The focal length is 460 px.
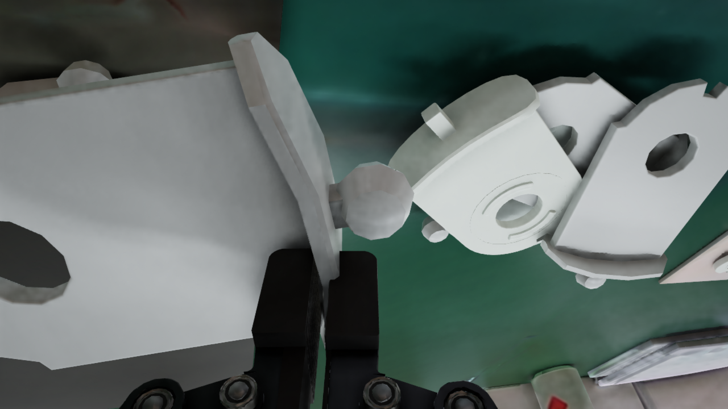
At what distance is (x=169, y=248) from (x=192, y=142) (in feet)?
0.071

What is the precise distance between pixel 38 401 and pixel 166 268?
359 mm

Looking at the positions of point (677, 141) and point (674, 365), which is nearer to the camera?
point (677, 141)

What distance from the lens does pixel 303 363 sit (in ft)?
0.210

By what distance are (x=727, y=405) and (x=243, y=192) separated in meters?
0.868

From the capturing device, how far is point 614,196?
0.183m

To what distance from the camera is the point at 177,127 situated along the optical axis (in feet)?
0.223

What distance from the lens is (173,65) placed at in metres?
0.135

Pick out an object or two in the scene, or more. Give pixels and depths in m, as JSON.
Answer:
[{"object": "white plastic component", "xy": [625, 235], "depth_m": 0.197}]

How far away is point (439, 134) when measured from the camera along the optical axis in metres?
0.150

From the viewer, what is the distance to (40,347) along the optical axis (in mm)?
92

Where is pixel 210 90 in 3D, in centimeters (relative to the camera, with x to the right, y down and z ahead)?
(-2.2, -1.6, 6.5)

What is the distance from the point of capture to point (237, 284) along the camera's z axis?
85 mm

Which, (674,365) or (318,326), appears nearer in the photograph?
(318,326)

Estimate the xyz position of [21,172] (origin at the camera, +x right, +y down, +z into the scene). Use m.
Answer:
(-0.053, -0.005, 0.071)

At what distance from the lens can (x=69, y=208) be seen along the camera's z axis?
0.075 metres

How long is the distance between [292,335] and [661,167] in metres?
0.186

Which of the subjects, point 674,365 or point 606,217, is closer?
point 606,217
